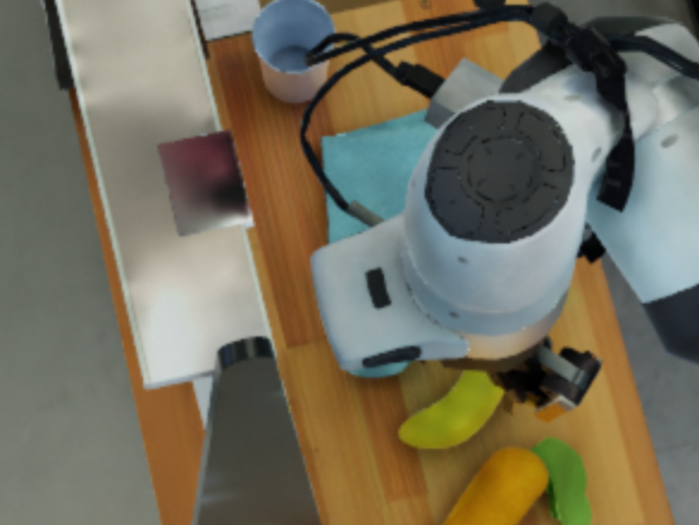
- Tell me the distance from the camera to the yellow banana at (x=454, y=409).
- 1.86 metres
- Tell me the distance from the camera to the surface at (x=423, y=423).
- 1.87 metres
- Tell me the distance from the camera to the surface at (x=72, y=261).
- 2.52 metres
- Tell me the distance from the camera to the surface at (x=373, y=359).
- 1.63 metres
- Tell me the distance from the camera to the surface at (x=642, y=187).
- 1.53 metres
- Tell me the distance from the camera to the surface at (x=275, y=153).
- 1.94 metres
